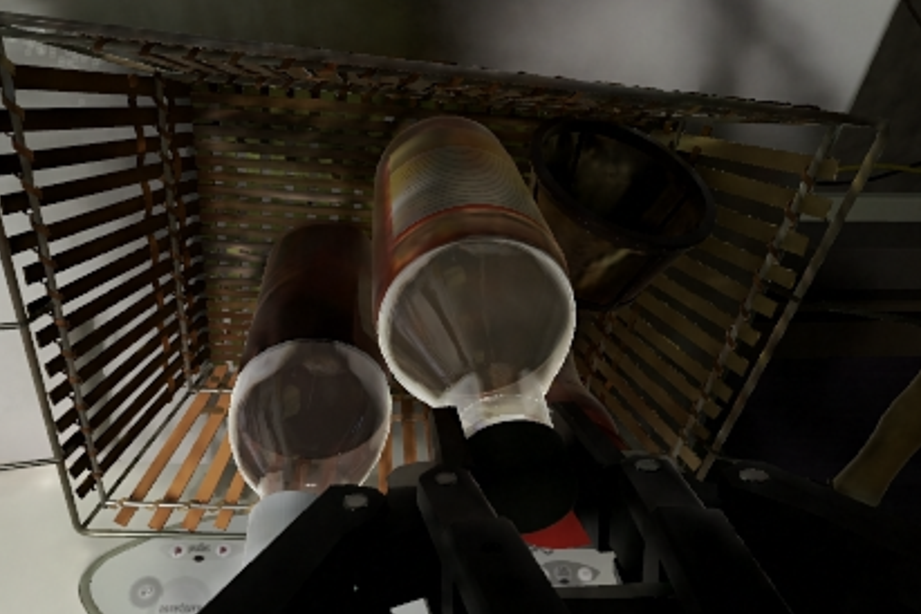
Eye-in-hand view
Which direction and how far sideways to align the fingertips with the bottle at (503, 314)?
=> Right 2 mm.
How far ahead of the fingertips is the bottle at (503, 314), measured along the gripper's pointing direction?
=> Around 15 mm.
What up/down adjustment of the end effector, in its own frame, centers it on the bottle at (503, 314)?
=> Up 31 mm.
